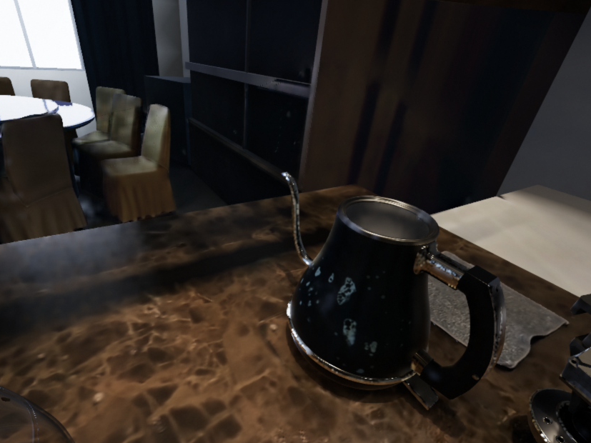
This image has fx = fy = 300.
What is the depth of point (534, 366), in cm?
34.8
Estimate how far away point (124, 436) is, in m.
0.255
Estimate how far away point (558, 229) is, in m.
1.017
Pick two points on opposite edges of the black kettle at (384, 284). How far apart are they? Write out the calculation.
Actual size ≈ 19.1 cm
Opposite edges: (354, 387), (408, 203)
Size in pixels = √((408 - 354)² + (387 - 203)²) = 192 px
